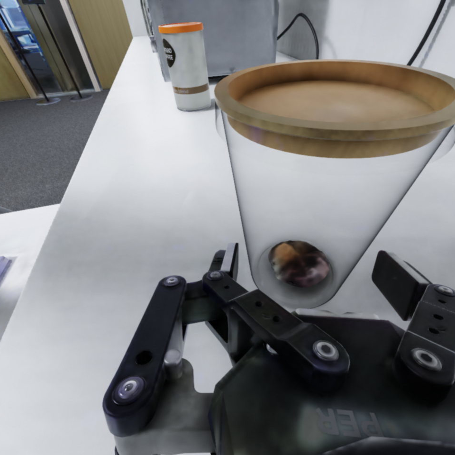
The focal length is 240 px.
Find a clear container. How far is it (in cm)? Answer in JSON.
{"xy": [290, 232], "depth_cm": 10.7}
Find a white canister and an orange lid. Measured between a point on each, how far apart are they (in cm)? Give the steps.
White canister: pixel (186, 59), depth ≈ 41.6 cm
Orange lid: pixel (178, 29), depth ≈ 38.5 cm
Difference across the image ≈ 2.9 cm
Depth difference = 41.6 − 38.5 = 3.1 cm
Distance = √(difference across the image² + depth difference²) = √(2.9² + 3.1²) = 4.2 cm
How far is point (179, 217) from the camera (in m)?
0.248
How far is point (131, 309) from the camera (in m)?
0.177
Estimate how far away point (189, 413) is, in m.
0.061
